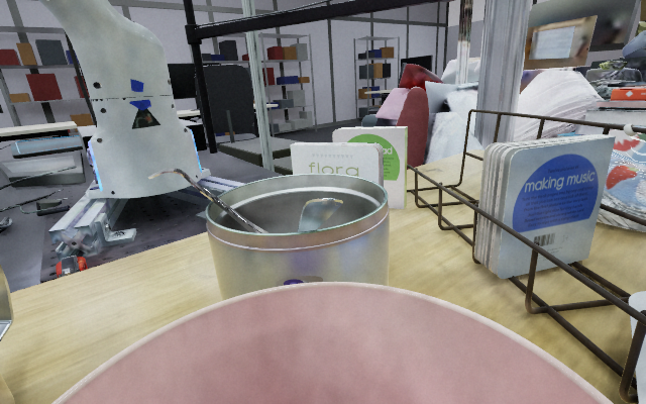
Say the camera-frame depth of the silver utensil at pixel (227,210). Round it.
21 cm.

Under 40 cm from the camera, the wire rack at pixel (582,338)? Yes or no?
Yes.

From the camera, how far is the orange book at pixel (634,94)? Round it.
64 cm.

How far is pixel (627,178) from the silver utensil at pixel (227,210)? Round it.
36 cm.

